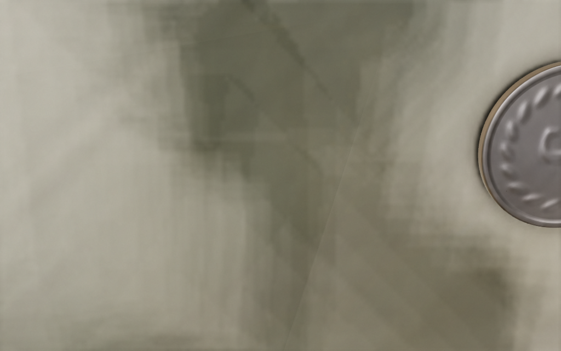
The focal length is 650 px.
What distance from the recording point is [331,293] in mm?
100

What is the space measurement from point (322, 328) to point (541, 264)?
0.035 m

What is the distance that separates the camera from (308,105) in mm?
89

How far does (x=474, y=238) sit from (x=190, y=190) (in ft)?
0.140

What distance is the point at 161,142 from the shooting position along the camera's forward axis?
9.0cm

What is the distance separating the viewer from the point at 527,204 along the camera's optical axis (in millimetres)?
92

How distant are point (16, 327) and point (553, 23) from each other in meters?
0.090

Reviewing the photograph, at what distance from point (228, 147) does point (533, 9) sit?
45mm

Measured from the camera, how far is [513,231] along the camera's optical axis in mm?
97

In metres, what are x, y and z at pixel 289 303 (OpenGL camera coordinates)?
(0.001, -0.020, -0.100)

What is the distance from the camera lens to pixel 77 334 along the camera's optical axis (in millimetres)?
101

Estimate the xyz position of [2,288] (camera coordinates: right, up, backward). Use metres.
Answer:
(-0.042, -0.017, -0.098)

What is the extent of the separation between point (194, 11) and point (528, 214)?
0.055 meters

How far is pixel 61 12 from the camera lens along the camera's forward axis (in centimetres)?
8.4

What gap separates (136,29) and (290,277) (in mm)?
42

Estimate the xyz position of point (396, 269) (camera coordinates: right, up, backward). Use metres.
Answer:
(0.018, -0.014, -0.098)

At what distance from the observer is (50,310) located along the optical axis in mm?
99

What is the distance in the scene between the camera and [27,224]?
3.71 inches
